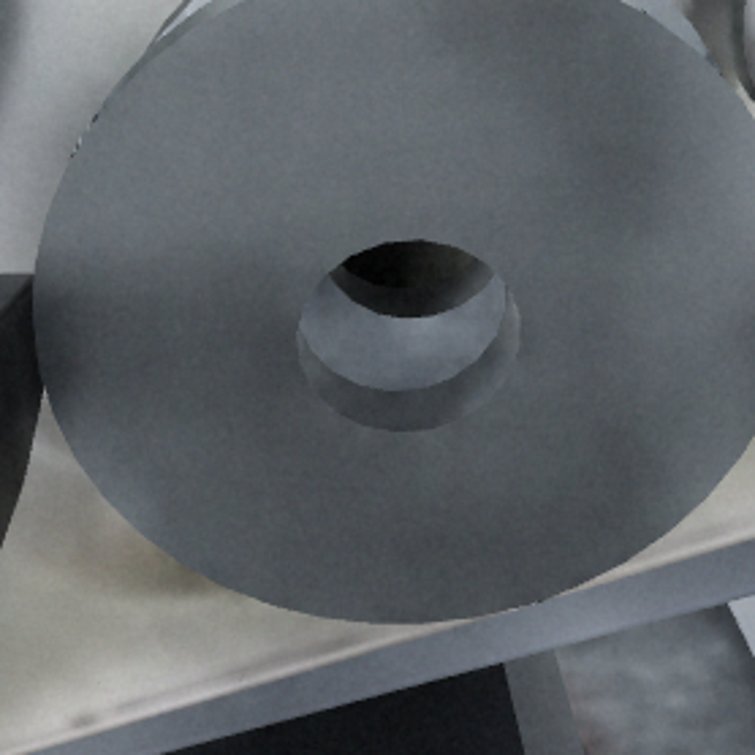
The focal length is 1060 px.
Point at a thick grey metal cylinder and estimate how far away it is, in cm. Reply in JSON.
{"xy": [237, 101], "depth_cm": 9.5}
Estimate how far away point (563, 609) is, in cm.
19.7
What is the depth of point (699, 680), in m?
1.263
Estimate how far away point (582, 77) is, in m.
0.093
